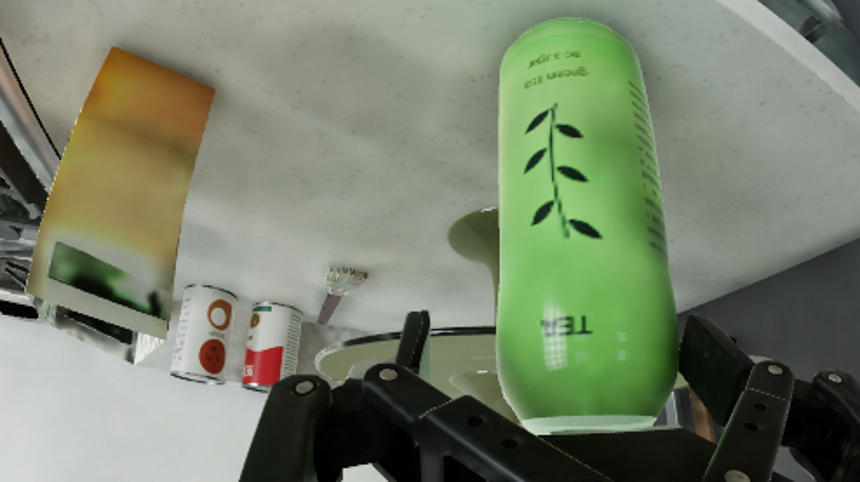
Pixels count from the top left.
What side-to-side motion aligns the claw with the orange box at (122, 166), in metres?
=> left: 0.193 m
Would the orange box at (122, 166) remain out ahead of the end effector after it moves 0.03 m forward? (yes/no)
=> yes
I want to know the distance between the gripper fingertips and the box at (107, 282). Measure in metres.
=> 0.192 m
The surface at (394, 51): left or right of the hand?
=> left
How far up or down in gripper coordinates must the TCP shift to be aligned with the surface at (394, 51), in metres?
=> up: 0.104 m
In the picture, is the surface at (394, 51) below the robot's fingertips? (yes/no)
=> no
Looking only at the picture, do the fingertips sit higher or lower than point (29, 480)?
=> higher
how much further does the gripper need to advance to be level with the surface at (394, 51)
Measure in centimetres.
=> 9.1 cm
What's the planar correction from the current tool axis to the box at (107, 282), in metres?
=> left: 0.190 m and up: 0.015 m
